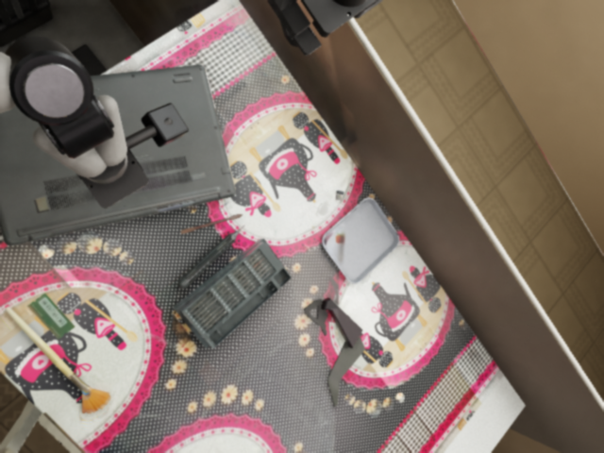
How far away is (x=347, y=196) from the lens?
929 mm

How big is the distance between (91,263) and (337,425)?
54.5 cm

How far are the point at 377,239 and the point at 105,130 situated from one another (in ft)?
2.02

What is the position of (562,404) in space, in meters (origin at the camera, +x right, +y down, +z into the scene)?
(0.560, 0.383, 1.000)

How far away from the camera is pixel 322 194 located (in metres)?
0.91

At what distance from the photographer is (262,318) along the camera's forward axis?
85.3 centimetres

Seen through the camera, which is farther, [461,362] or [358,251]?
[461,362]

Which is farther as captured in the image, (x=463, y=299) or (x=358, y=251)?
(x=463, y=299)

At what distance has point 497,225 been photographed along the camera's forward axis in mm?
2061

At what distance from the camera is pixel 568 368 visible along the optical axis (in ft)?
2.92

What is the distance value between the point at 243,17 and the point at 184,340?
59.2 cm

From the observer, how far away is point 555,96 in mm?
1945

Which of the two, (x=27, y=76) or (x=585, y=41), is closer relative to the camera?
(x=27, y=76)

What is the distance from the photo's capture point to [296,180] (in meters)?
0.89

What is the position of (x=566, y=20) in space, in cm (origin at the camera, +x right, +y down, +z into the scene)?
(97.4, -75.8, 170.9)

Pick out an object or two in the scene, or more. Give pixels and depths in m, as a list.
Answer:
- green memory module (63, 325): 0.727 m
- dark grey bit tray (251, 276): 0.805 m
- cream handled fan brush (91, 397): 0.733 m
- light grey flat tray (356, 248): 0.930 m
- dark grey bit case (196, 290): 0.791 m
- dark grey screwdriver (228, 242): 0.815 m

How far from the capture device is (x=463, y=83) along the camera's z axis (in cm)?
201.4

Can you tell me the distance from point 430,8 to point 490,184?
2.597ft
